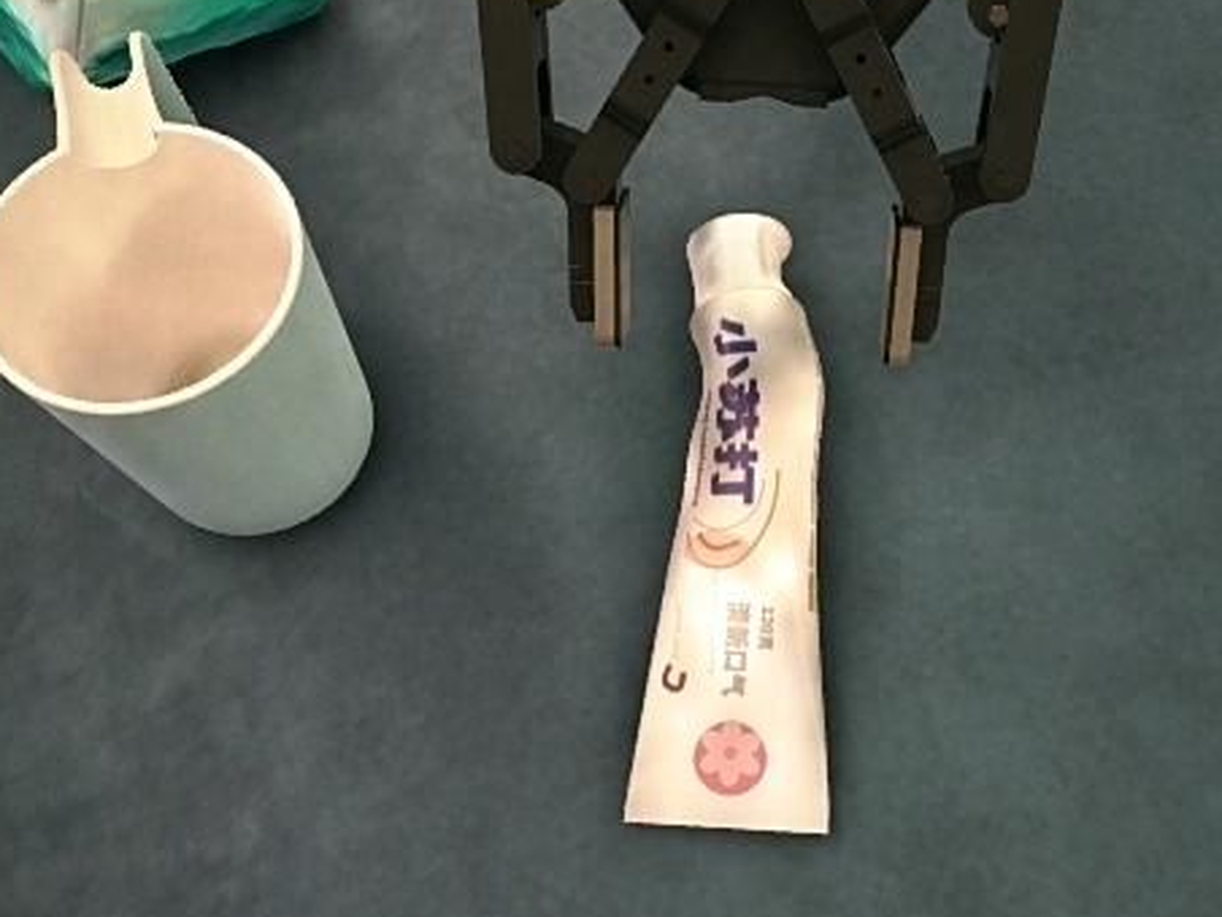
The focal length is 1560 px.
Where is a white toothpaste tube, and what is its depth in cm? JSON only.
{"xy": [761, 766], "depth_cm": 42.5}
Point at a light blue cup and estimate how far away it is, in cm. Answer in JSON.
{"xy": [117, 279], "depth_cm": 42.3}
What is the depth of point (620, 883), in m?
0.420
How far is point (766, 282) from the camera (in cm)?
45.3
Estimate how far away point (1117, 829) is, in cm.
42.8
